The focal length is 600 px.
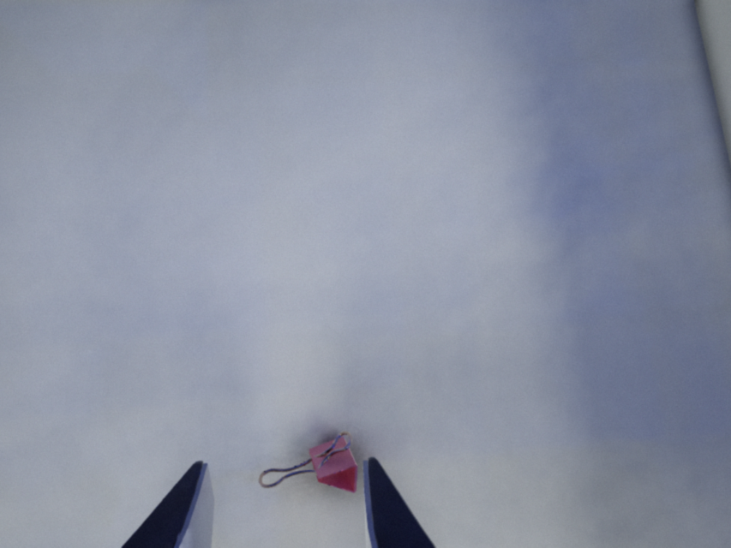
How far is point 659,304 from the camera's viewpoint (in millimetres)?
170

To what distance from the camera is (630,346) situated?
0.550ft

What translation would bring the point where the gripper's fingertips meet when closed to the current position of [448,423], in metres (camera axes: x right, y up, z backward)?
(0.037, -0.002, -0.055)

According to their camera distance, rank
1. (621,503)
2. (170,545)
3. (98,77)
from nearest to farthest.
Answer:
(170,545), (621,503), (98,77)

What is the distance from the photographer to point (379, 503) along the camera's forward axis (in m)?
0.092

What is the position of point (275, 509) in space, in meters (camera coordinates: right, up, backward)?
(-0.024, -0.062, -0.156)

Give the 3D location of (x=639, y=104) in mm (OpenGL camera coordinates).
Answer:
(83, 51, -182)

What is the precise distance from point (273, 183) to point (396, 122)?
4.1 cm

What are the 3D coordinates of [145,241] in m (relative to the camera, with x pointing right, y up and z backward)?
(-0.064, 0.010, -0.170)

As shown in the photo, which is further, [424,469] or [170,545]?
[424,469]

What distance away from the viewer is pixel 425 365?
0.165m

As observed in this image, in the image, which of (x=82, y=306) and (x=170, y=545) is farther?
(x=82, y=306)

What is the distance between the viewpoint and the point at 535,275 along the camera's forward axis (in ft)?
0.561

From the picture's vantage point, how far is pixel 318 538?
15.5 centimetres

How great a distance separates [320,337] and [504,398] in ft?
0.174

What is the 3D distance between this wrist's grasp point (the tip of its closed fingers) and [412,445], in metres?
0.061

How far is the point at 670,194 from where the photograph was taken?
0.580ft

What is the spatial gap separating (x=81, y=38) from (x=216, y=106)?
0.159 feet

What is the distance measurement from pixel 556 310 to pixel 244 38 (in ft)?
0.408

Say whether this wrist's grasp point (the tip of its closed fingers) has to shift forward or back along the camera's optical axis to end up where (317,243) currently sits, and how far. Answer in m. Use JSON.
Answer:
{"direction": "forward", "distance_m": 0.064}

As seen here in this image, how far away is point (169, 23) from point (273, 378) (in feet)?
0.377

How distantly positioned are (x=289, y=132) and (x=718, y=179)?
127mm

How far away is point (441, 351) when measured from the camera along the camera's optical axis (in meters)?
0.166

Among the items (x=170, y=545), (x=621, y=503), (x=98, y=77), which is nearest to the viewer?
(x=170, y=545)

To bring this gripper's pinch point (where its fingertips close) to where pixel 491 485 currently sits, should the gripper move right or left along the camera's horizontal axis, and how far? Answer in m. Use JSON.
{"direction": "right", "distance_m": 0.048}

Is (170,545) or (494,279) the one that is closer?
(170,545)

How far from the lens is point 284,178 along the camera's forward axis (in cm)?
17.5
